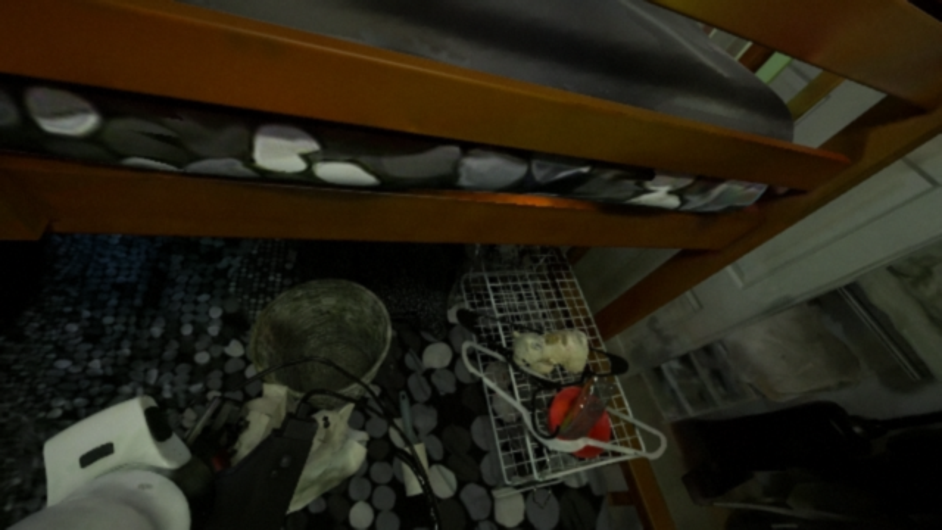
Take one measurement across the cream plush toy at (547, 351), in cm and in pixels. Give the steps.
True span: about 15.8 cm
Opposite edges: (511, 351), (588, 351)
Span in the image = 588 - 511 = 77 px
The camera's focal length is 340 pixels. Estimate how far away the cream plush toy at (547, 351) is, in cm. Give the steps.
Distance = focal length * true span / span in the image = 340 * 15.8 / 77 = 69.8 cm
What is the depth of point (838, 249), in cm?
111.6
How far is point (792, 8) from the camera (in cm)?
29.3
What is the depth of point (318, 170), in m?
0.330
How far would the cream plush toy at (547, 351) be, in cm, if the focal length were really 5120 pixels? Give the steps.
Distance = focal length * true span / span in the image = 5120 * 15.8 / 77 = 1050.6 cm
